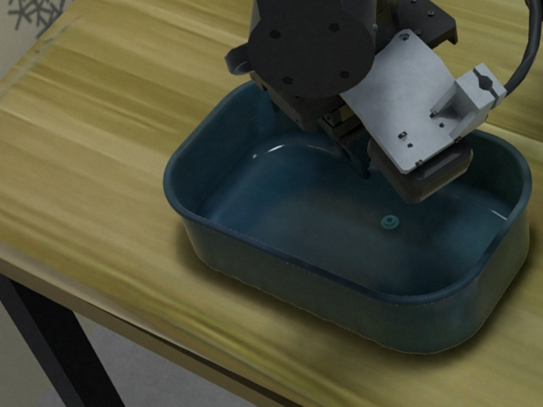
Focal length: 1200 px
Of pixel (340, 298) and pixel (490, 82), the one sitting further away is pixel (340, 298).
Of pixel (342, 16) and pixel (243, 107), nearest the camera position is pixel (342, 16).
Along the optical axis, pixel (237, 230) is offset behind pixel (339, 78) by 251mm.
